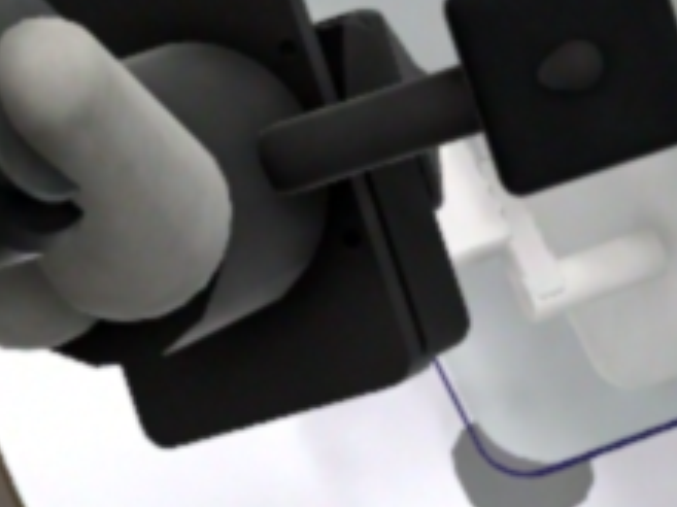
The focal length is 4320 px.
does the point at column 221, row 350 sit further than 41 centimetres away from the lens yep
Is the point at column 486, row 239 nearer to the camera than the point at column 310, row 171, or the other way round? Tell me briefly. The point at column 310, row 171 is nearer.
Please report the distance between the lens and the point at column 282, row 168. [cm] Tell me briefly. Depth: 83.9 centimetres.
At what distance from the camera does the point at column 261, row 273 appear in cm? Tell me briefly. About 84.6 centimetres from the camera.
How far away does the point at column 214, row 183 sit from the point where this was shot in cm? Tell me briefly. The point at column 214, row 183 sits about 81.5 centimetres away.
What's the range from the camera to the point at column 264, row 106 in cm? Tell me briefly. Maybe 85.1 centimetres.
